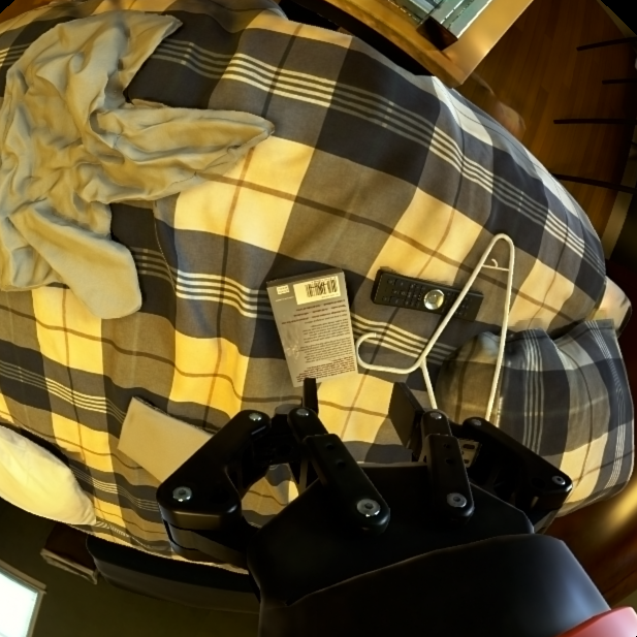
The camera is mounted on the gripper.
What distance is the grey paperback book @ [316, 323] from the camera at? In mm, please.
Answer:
431 mm
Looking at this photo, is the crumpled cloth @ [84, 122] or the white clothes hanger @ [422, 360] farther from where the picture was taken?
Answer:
the white clothes hanger
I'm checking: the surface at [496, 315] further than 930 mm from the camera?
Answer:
no
